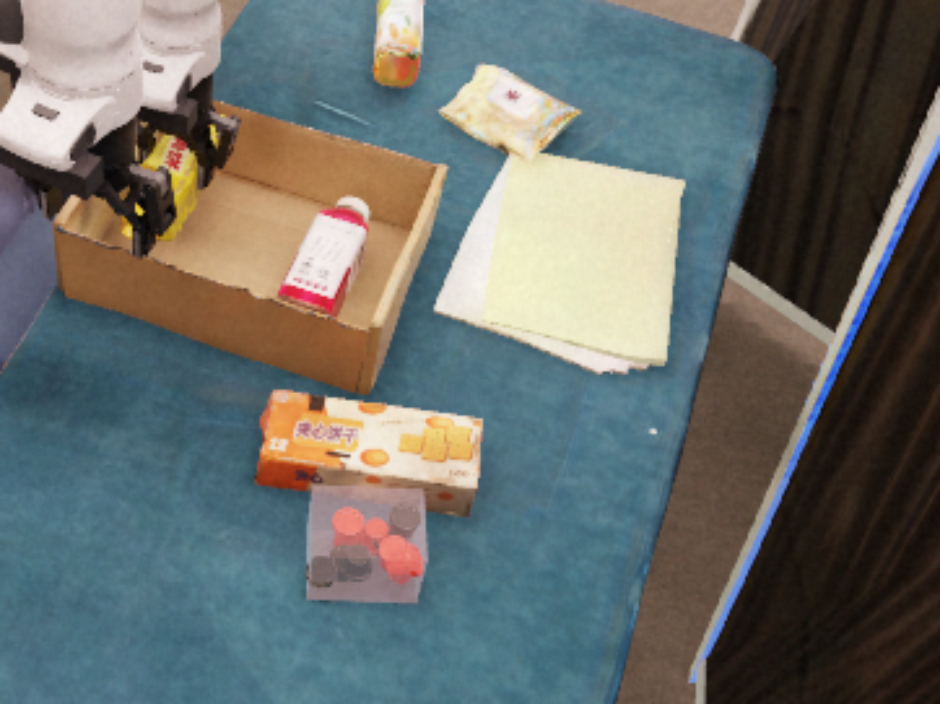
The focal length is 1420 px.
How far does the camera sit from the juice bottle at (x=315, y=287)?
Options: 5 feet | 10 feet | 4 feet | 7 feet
5 feet
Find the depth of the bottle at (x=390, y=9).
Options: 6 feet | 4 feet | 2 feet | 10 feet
6 feet
